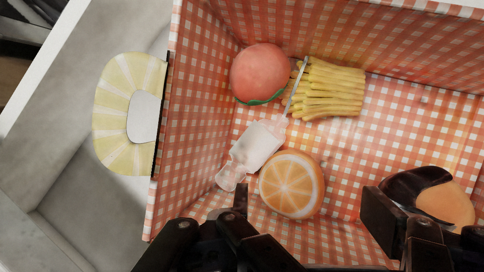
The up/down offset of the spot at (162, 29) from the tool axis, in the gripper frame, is 11.5 cm up.
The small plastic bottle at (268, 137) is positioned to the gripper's left.
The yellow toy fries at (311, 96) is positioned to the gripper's right.
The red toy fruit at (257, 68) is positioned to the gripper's left.
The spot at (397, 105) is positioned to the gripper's right.
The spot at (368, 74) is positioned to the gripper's right.
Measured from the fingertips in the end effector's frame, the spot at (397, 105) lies 9.1 cm right, 4.6 cm up and 7.8 cm forward.
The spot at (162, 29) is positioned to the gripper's left.
